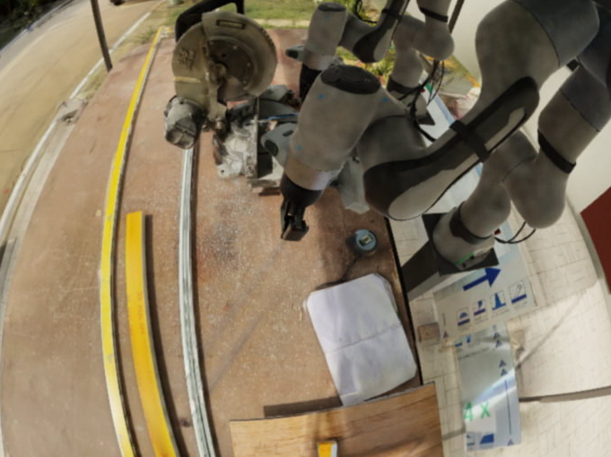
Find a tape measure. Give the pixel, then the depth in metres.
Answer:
(368, 242), 0.702 metres

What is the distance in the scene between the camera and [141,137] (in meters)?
0.88

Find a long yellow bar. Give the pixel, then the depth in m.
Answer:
[152, 396], 0.488 m

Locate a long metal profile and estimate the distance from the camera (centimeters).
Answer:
(199, 426), 48.7 centimeters

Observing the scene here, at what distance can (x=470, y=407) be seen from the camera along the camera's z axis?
3.798ft

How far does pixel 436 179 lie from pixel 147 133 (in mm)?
986

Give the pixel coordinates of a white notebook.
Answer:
(355, 311)

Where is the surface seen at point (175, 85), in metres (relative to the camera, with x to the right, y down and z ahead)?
(-0.350, -0.379, 0.632)

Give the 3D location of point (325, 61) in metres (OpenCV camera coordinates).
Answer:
(0.049, -0.427, 0.634)

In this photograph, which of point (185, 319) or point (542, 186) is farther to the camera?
point (185, 319)

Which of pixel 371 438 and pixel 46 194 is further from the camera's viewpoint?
pixel 46 194

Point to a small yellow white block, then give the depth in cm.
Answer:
(330, 447), 41.2 cm

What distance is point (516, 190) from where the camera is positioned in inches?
17.29

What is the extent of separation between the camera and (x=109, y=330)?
1.812 feet

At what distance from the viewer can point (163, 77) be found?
107.1cm

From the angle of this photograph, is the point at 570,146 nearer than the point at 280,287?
Yes

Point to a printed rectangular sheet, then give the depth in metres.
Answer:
[495,373], 1.076 metres

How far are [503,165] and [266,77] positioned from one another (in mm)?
600

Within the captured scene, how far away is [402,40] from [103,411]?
4.550 ft

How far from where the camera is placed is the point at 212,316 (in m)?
0.62

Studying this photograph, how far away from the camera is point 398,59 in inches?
32.44

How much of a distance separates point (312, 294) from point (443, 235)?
38.6cm

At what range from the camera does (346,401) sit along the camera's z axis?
0.54m
